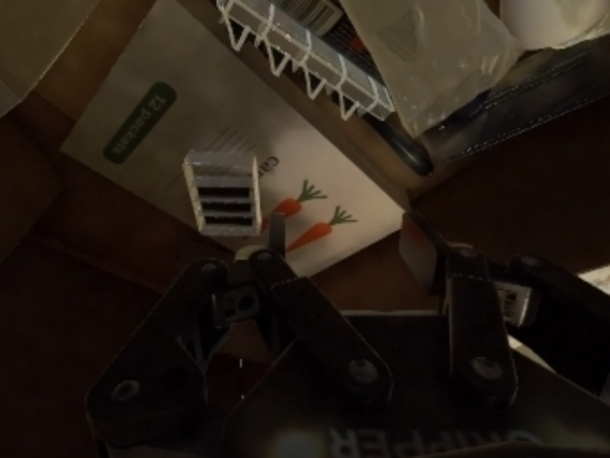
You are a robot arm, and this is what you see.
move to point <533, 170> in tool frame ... 113 mm right, 19 mm up, 33 mm forward.
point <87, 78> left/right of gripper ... Left.
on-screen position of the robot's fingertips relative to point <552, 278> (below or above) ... Above.
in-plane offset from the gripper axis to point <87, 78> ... 138 mm left, 67 mm up.
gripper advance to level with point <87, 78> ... 55 mm.
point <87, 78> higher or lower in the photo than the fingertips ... Higher.
